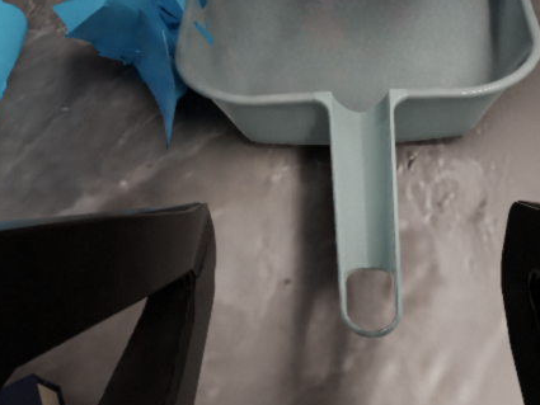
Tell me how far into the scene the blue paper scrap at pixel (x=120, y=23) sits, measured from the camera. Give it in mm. 177 millimetres
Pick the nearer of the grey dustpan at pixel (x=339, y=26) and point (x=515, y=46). Point (x=515, y=46)
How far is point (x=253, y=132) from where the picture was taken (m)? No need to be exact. 0.19 metres
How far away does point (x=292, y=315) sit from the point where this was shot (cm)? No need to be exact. 16 centimetres
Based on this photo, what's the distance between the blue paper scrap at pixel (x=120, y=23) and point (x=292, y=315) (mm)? 102 millimetres
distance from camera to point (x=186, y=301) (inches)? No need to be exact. 3 inches
